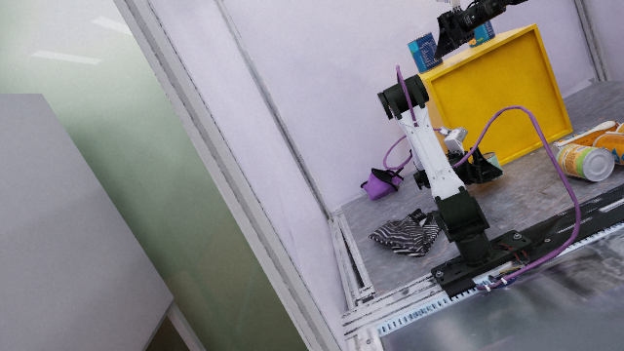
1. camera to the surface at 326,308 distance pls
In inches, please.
The surface at 326,308 has a depth from the camera of 29.0 inches.
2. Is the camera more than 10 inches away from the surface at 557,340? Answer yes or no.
yes
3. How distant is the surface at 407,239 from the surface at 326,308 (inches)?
The surface at 326,308 and the surface at 407,239 are 12.4 inches apart.
